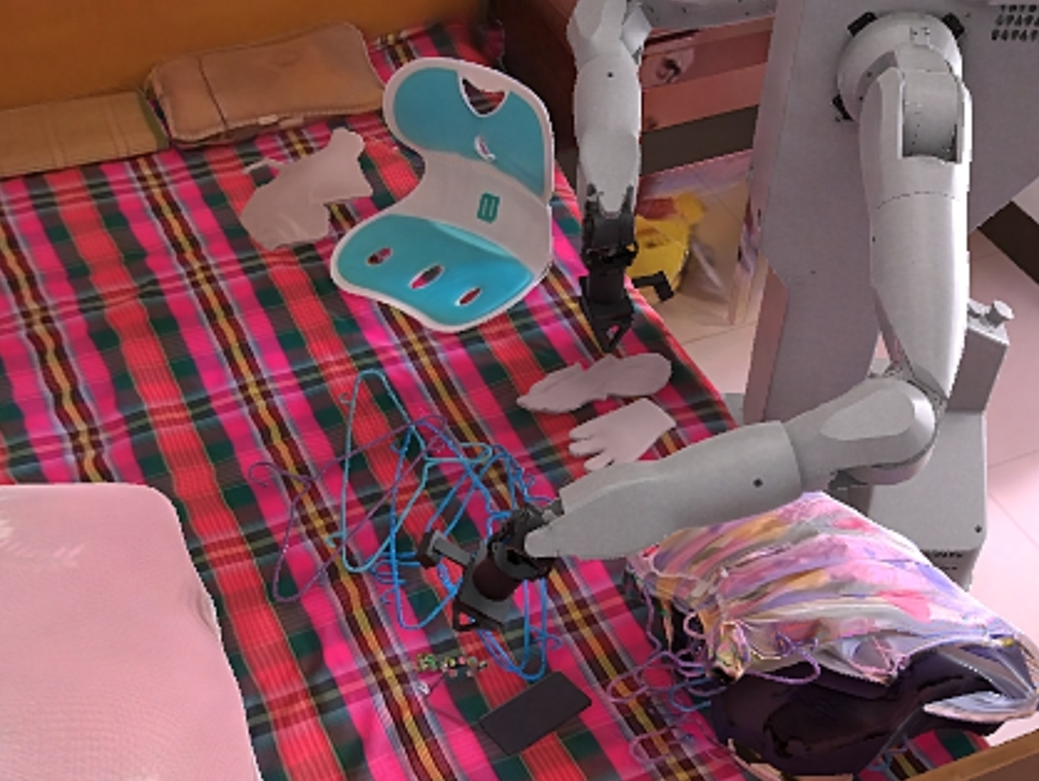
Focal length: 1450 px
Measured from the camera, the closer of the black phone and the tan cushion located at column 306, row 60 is the black phone.
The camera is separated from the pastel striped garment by 189 cm.
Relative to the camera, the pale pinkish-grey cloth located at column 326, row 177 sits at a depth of 270 cm.
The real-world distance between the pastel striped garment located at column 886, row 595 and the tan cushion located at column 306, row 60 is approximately 166 cm.
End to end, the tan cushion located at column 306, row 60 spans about 43 cm.
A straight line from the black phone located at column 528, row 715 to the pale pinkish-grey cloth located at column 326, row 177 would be 126 cm long.
